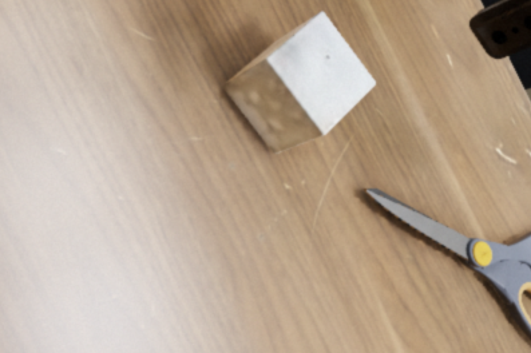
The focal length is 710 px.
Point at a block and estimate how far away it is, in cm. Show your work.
Position in the image: (320, 87)
Edge pixels: (251, 125), (350, 49)
Size in the image = √((350 - 251)² + (125 - 49)²) = 125 px
Real size ≈ 7.4 cm
Depth = focal length × real size / size in the image = 710 × 7.4 / 125 = 42.0 cm
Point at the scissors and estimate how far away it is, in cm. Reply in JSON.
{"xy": [508, 258], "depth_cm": 48.5}
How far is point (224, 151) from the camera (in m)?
0.42
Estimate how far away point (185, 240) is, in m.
0.40
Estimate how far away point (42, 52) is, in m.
0.39
